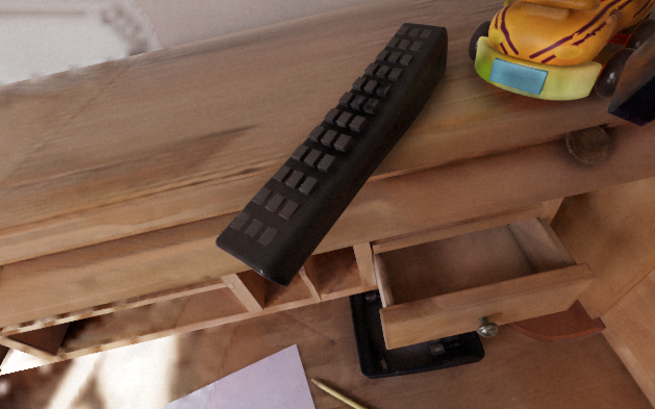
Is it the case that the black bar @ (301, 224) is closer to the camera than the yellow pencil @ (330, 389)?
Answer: yes
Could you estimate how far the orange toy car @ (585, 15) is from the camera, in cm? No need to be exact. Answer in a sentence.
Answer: From the look of it, the orange toy car @ (585, 15) is 17cm from the camera.
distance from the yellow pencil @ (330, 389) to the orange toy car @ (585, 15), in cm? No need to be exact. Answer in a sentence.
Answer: The distance separating the yellow pencil @ (330, 389) and the orange toy car @ (585, 15) is roughly 52cm.
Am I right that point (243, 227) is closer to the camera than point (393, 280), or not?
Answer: yes
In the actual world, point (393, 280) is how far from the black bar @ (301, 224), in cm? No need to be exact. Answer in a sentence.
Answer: A straight line from point (393, 280) to the black bar @ (301, 224) would be 30cm long.
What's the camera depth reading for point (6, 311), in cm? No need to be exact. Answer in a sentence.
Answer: Point (6, 311) appears at a camera distance of 26cm.
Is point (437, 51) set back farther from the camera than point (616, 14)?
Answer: yes
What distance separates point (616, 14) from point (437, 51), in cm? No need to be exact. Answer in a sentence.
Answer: Point (437, 51) lies at a distance from point (616, 14) of about 10cm.
